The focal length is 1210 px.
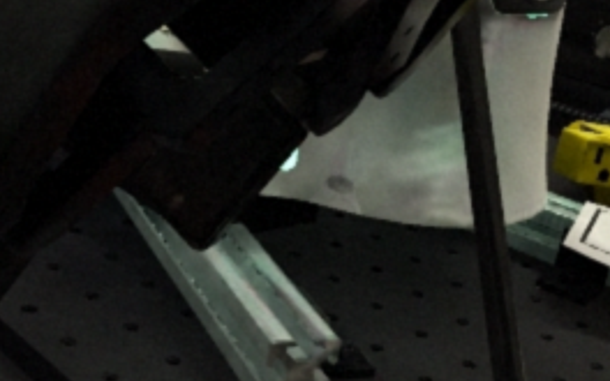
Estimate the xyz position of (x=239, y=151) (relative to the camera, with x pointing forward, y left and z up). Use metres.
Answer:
(0.252, 0.013, 0.008)

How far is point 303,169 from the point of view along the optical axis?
1.485 feet

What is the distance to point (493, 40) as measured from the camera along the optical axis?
1.453ft

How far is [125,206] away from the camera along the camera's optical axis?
1.745ft

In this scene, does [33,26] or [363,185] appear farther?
[363,185]

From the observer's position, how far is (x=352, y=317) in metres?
0.480

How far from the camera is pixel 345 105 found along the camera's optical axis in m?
0.242

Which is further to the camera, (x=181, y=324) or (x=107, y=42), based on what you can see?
(x=181, y=324)

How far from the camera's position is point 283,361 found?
1.308ft

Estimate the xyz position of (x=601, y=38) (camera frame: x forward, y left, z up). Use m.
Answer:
(1.482, -0.370, 0.190)

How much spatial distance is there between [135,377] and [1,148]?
0.280m

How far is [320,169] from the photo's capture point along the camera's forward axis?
45.2 cm

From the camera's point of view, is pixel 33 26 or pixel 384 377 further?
pixel 384 377

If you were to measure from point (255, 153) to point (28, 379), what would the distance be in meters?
0.201

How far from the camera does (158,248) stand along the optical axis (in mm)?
494

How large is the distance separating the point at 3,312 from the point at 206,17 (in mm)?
288

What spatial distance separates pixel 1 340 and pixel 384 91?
0.225m

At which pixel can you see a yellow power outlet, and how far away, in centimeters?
(597, 165), 67.6 centimeters
